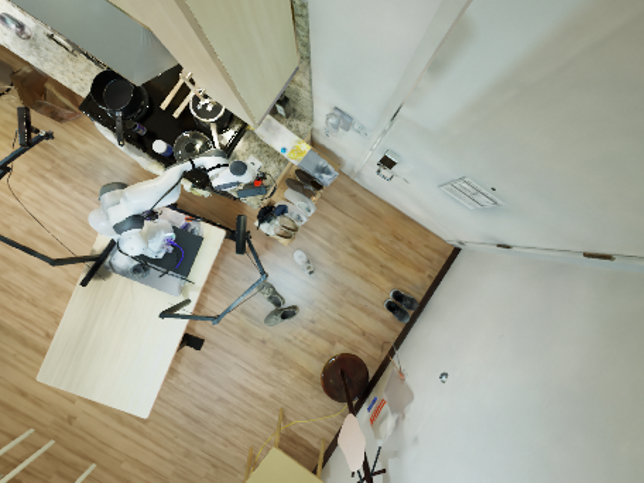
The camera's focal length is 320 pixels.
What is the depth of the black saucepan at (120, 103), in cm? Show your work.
True size: about 20.9 cm
Opposite edges: (107, 111), (141, 92)
Size in pixels = sqrt((141 - 107)^2 + (111 - 92)^2) = 39 px
Distance from the camera = focal length * true size / size in pixels = 320 * 20.9 / 39 = 171.5 cm
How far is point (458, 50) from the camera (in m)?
0.72
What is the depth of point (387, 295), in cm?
275.9
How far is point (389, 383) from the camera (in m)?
2.44
